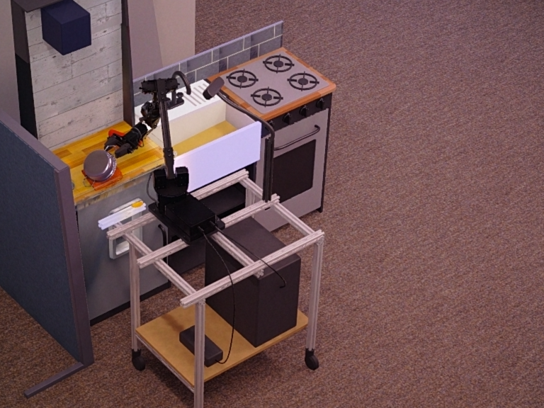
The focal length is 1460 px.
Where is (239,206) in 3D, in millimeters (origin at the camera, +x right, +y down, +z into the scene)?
(-106, 8, 4794)

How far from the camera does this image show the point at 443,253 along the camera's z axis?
4861 mm

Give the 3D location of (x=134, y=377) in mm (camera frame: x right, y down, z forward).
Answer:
(-410, 517, 4363)

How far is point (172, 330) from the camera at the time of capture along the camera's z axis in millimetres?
4280

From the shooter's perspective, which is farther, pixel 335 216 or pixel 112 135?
pixel 335 216

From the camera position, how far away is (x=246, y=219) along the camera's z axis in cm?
426.4

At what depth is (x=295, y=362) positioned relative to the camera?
444.0 cm

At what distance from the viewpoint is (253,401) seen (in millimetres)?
4307

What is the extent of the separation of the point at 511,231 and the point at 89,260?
4.895ft

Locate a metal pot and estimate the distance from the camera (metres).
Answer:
[103, 170], 4.184 metres

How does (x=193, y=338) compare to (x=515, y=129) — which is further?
(x=515, y=129)

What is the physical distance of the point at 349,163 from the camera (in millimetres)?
5227

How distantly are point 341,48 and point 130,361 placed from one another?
75.13 inches

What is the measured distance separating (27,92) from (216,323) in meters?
0.870

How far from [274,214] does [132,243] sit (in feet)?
2.797

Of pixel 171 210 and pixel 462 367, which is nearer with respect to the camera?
pixel 171 210

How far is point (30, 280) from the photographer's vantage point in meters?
4.413

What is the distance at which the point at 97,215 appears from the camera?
14.019 ft
